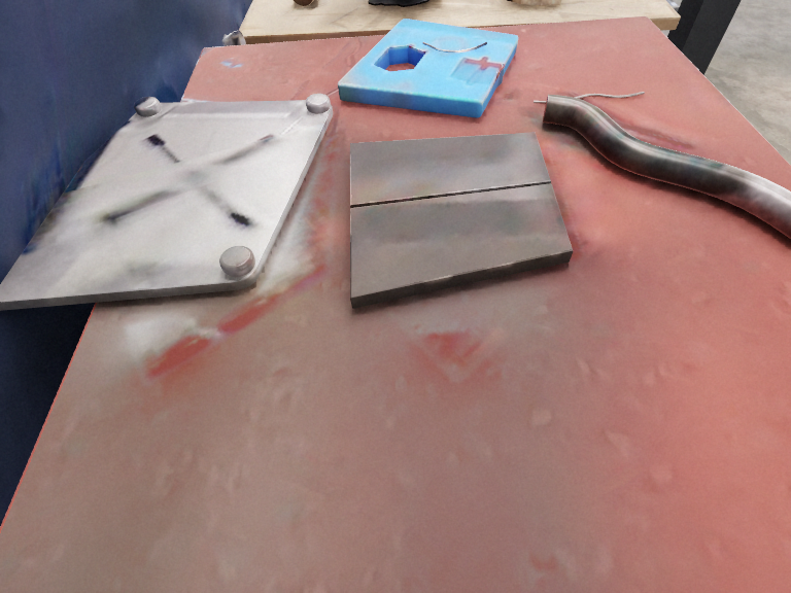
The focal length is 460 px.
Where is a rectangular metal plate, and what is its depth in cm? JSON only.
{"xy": [513, 162], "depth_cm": 34.9}
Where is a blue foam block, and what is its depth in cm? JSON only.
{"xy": [473, 82], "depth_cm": 41.3}
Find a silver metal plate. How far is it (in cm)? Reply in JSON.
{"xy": [159, 211], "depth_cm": 33.4}
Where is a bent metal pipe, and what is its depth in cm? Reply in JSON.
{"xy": [596, 121], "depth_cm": 36.1}
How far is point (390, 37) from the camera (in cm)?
47.6
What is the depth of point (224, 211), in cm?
33.2
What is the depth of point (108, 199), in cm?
34.3
